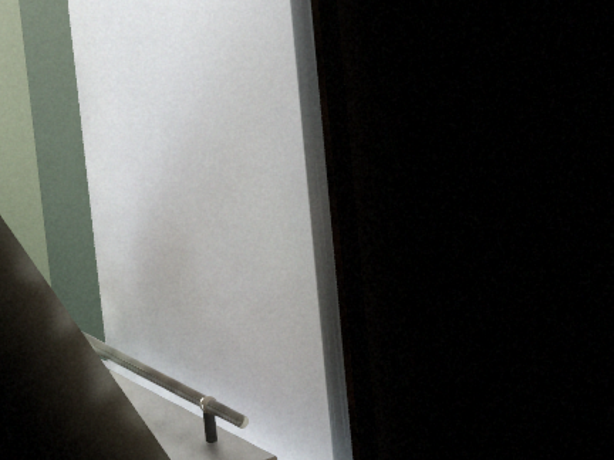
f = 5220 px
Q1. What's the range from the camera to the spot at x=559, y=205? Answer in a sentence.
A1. That's 3.99m.

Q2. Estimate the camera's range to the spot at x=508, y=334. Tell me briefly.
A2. Maybe 4.00m.

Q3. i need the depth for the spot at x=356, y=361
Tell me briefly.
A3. Maybe 3.92m.

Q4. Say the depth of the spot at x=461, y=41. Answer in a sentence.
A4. The camera is 3.90m from the spot at x=461, y=41.

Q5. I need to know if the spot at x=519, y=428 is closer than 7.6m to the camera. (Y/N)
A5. Y

